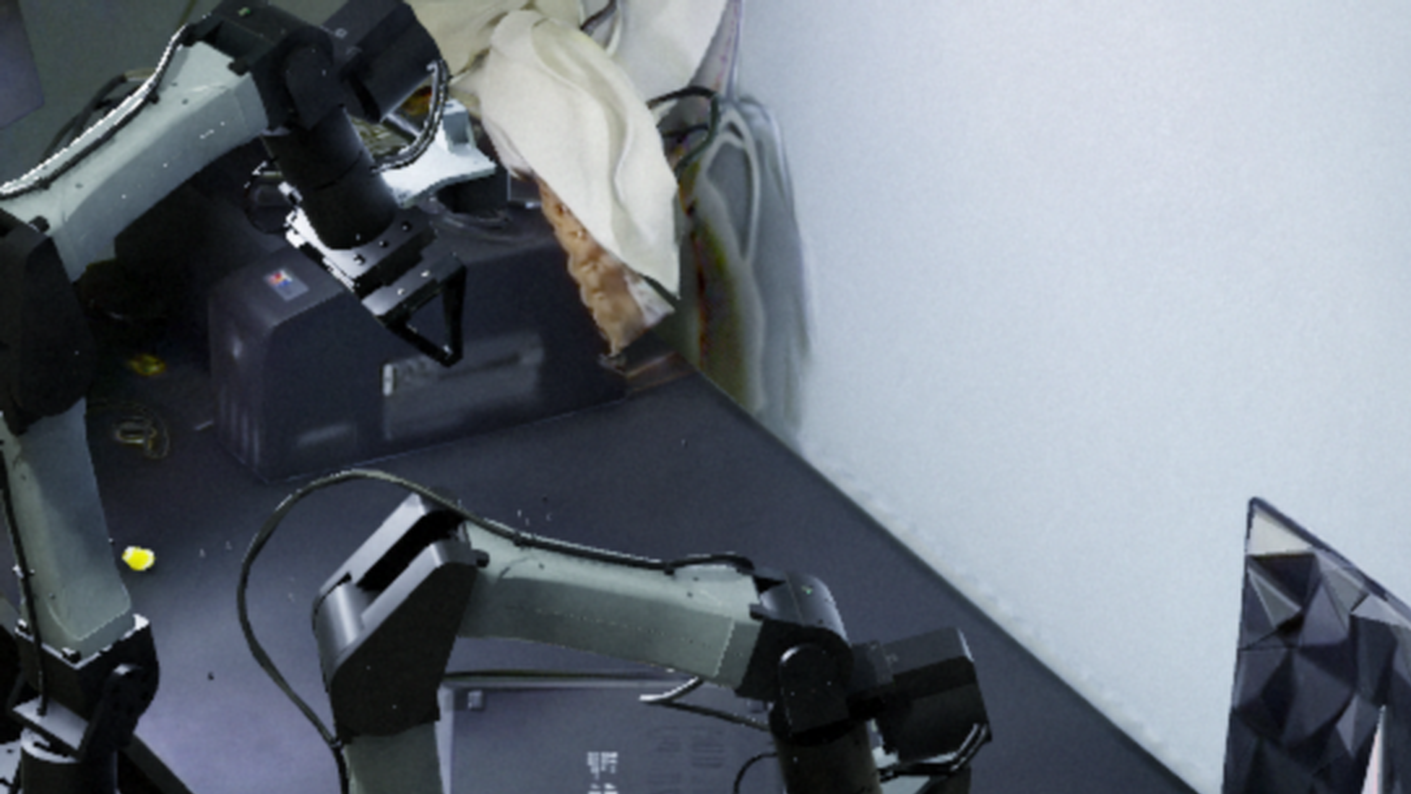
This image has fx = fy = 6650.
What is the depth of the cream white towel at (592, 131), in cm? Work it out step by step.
True span ≈ 10.9 cm
Edge pixels: (517, 174), (645, 102)
Span in pixels = √((645 − 517)² + (174 − 102)²) = 147 px
Distance from the camera = focal length × true span ÷ span in pixels = 6650 × 10.9 ÷ 147 = 493.1 cm
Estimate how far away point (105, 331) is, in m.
5.026
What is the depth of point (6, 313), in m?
4.140
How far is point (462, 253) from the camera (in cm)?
483.9
